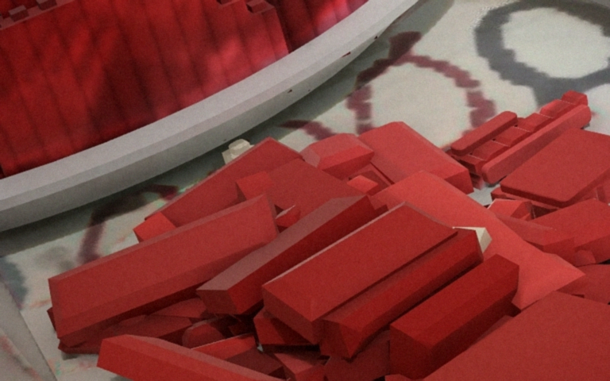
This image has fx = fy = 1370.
The straight-line distance between the spot at (x=52, y=196) and the red brick at (x=430, y=279) is 0.15 m.
Measured from the camera, the red brick at (x=430, y=279) is 0.28 m away.
In terms of distance to the camera, between the spot at (x=183, y=232) and the spot at (x=605, y=75) the larger belongs to the spot at (x=605, y=75).
Measured point to point, the spot at (x=605, y=75) and the spot at (x=206, y=102) are 0.11 m apart.
